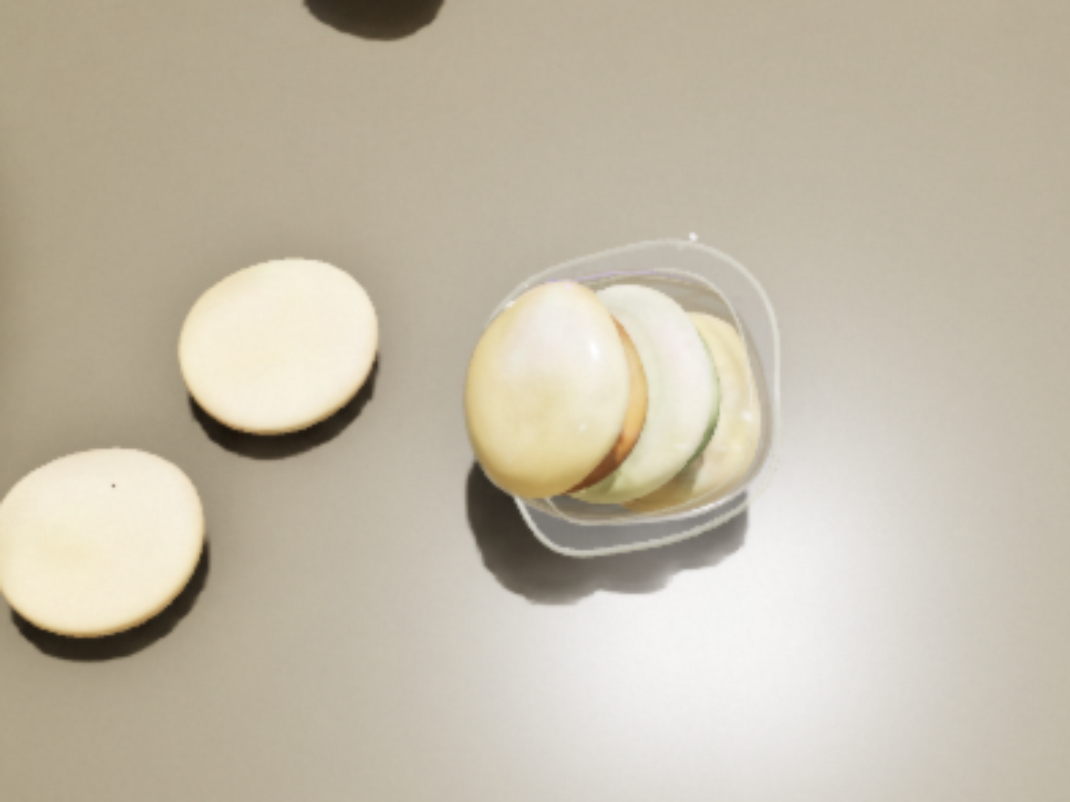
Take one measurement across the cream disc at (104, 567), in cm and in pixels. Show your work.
Actual size: about 2.2 cm
Edges: (76, 454), (120, 632)
Apparent size = sqrt((120 - 76)^2 + (632 - 454)^2) = 183 px
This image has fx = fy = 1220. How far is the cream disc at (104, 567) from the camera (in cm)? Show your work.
Distance = focal length * actual size / apparent size = 1220 * 2.2 / 183 = 14.7 cm
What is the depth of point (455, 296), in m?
0.16
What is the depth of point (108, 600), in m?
0.14
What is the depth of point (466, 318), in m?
0.16
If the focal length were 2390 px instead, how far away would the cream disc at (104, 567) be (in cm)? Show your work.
Distance = focal length * actual size / apparent size = 2390 * 2.2 / 183 = 28.7 cm
